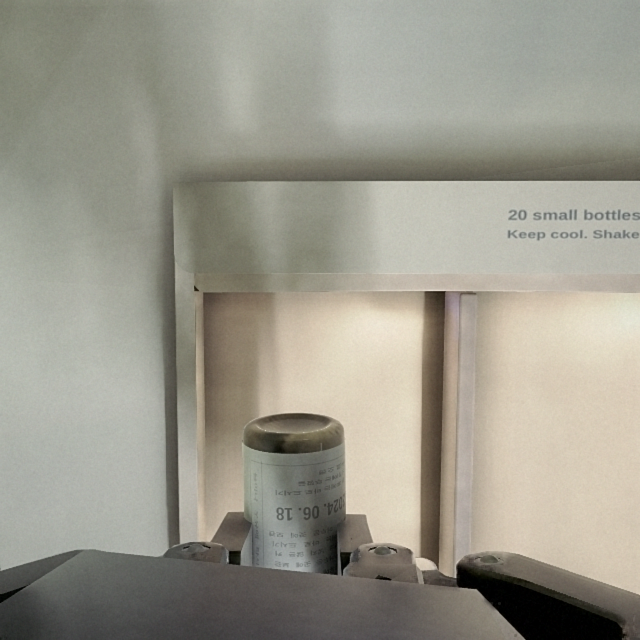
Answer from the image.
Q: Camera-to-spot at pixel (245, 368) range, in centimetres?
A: 25.6 centimeters
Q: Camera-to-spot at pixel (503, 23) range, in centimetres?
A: 24.5 centimeters
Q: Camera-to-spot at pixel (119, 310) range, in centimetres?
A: 25.6 centimeters
